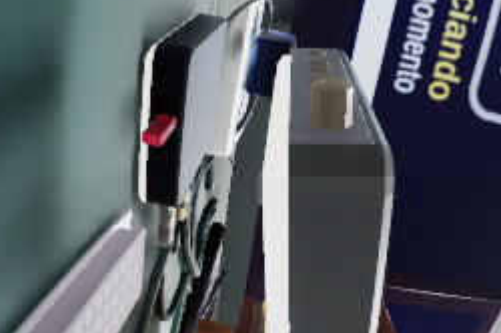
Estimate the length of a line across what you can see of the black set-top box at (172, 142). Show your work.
True size ≈ 15.1 cm
Opposite edges: (160, 244), (188, 20)
Size in the image = √((188 - 160)² + (244 - 20)²) = 226 px
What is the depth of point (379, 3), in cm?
49.9
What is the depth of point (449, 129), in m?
0.557
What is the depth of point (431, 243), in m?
0.626
